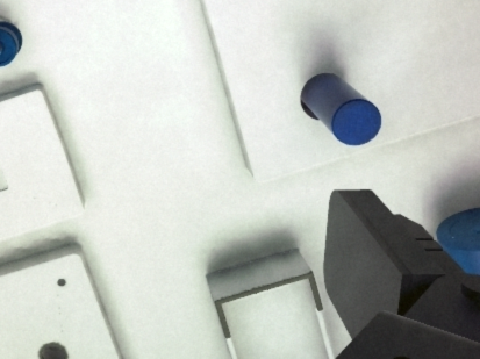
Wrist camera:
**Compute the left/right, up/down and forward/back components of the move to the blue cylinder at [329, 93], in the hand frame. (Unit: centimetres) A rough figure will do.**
right by 7, then up by 0, then forward by 10

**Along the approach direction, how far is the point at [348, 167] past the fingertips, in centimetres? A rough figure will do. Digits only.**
13

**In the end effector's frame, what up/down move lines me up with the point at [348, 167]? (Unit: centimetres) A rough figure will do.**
down by 4

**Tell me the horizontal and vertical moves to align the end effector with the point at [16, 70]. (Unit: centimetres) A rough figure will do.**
left by 3, then up by 0

